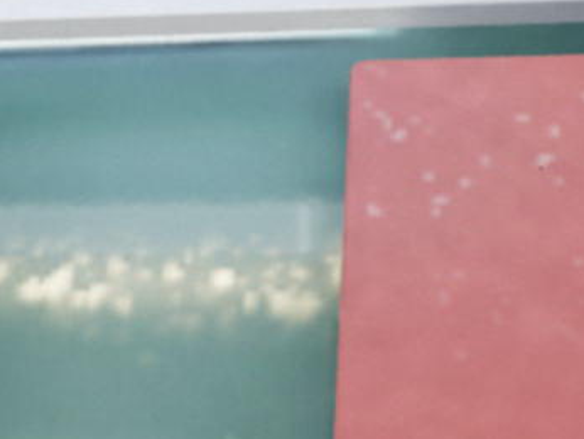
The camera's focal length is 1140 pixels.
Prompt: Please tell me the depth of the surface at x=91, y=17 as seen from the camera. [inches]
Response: 9.0 in or so.

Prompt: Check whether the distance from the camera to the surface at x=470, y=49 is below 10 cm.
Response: no

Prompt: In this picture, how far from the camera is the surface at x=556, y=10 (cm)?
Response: Roughly 22.2 cm from the viewpoint.

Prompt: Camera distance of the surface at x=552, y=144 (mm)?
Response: Depth: 199 mm.

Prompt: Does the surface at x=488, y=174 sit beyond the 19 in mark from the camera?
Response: no

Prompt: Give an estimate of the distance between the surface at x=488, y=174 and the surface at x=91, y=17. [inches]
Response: Around 3.4 in.

